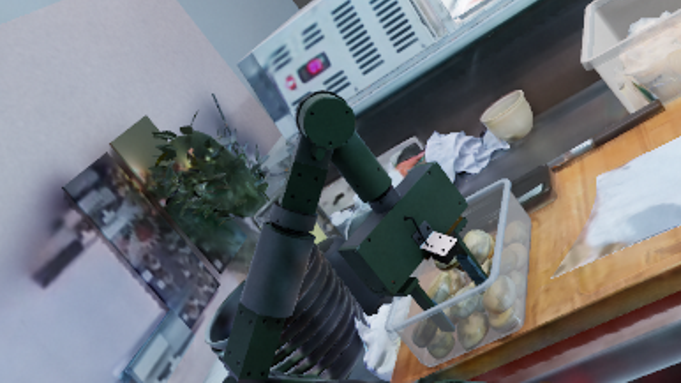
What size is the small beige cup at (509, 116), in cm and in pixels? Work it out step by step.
True span ≈ 9.1 cm
Endpoints: (493, 134), (526, 100)
Span in the image = √((526 − 493)² + (134 − 100)²) = 47 px
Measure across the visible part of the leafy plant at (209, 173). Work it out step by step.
True span ≈ 16.2 cm
Endpoints: (205, 218), (213, 137)
Span in the image = √((213 − 205)² + (218 − 137)²) = 81 px
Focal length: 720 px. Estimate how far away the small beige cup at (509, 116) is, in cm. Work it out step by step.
Distance = focal length × true span ÷ span in the image = 720 × 9.1 ÷ 47 = 139.4 cm
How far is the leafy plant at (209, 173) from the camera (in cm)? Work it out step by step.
Distance = focal length × true span ÷ span in the image = 720 × 16.2 ÷ 81 = 144.0 cm
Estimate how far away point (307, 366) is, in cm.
97.3
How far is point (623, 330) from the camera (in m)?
0.770
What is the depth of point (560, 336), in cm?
79.5
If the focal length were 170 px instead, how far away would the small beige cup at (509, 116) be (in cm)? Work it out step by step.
Distance = focal length × true span ÷ span in the image = 170 × 9.1 ÷ 47 = 32.9 cm
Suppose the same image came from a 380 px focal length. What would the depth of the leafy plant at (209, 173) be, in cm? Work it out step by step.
Distance = focal length × true span ÷ span in the image = 380 × 16.2 ÷ 81 = 76.0 cm
